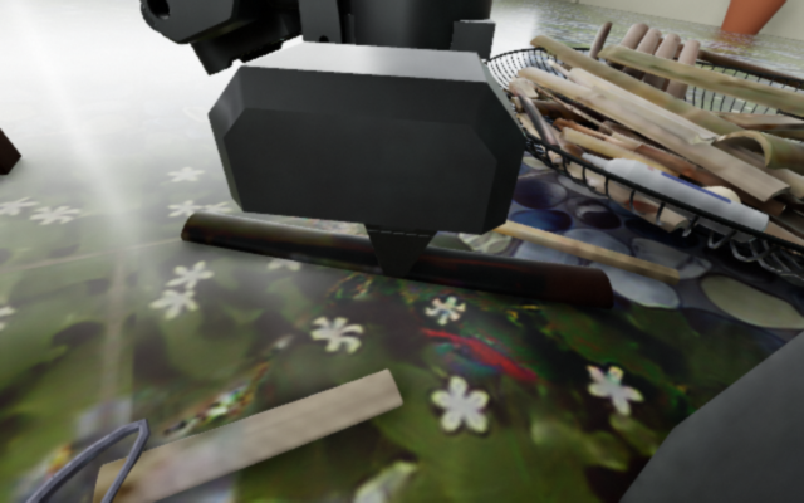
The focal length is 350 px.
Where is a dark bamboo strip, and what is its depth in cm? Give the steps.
Pixel: (451, 264)
Edge pixels: (183, 228), (611, 290)
Apparent size = √((611 − 183)² + (290 − 228)²) = 432 px
True size ≈ 23.4 cm
Depth = focal length × true size ÷ apparent size = 350 × 23.4 ÷ 432 = 19.0 cm
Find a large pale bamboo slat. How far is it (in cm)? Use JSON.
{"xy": [721, 162], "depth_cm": 23.7}
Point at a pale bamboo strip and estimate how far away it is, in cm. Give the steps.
Pixel: (243, 452)
Edge pixels: (245, 418), (261, 461)
Apparent size = √((261 − 245)² + (461 − 418)²) = 46 px
True size ≈ 1.5 cm
Depth = focal length × true size ÷ apparent size = 350 × 1.5 ÷ 46 = 11.4 cm
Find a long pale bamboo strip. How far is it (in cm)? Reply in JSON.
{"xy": [760, 160], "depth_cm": 23.4}
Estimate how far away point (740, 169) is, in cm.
23.0
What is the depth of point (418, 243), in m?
0.15
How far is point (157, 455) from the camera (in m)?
0.11
